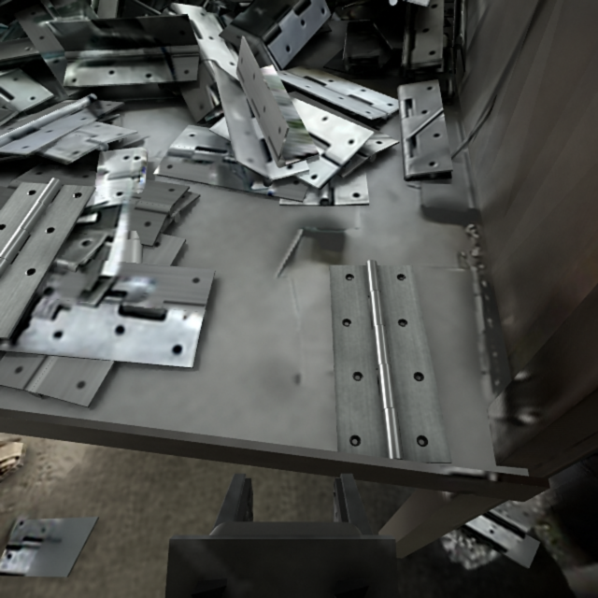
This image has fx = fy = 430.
The grey metal hinge at pixel column 390, row 432 appears at a camera distance of 22 cm.
Between the surface at column 362, row 279 and the steel hinge at pixel column 154, row 62, my fingertips are closest to the surface at column 362, row 279.
Viewed through the wrist-mounted camera, the surface at column 592, row 23 is displaced vertically from the gripper's boresight by 19 cm up.
The side-to-side move that centers the gripper on the grey metal hinge at pixel column 390, row 432 is 5 cm to the right.
The image puts the surface at column 592, row 23 at a depth of 20 cm.
Projected onto the approach axis, the distance from the fingertips to the surface at column 107, row 426 comes to 6 cm.
The surface at column 592, row 23 is positioned to the gripper's right.
